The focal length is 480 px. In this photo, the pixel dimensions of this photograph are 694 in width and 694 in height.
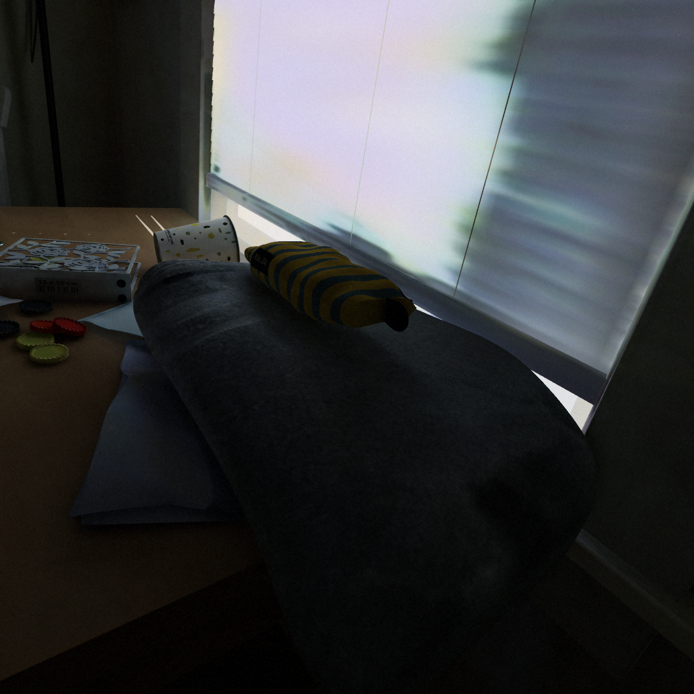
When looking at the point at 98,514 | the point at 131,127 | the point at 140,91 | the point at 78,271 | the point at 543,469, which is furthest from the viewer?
the point at 131,127

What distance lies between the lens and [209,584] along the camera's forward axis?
0.935 feet

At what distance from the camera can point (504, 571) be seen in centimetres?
26.9

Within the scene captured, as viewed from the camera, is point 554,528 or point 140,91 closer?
point 554,528

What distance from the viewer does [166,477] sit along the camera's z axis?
323mm

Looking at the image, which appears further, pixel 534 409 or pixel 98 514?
pixel 534 409

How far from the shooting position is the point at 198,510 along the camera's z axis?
1.070 feet

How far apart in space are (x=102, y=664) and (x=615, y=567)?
38.0 cm

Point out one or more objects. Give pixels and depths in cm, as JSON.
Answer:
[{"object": "white box", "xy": [13, 284], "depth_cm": 55.6}, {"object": "thin black pole", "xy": [42, 20], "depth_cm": 116.6}, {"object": "yellow disc", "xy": [48, 353], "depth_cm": 46.7}]

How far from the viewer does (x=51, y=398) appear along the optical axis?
16.31 inches

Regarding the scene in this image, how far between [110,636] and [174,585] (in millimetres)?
38

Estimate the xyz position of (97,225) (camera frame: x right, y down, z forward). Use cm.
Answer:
(-44.6, -21.8, 86.5)

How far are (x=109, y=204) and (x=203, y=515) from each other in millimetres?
1591

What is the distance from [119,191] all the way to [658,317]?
5.536 ft

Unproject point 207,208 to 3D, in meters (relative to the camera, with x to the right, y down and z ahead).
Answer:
(-0.303, -0.301, 1.051)

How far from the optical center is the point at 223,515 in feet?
1.074

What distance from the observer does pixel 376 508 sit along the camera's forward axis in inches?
10.11

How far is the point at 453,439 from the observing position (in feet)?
1.029
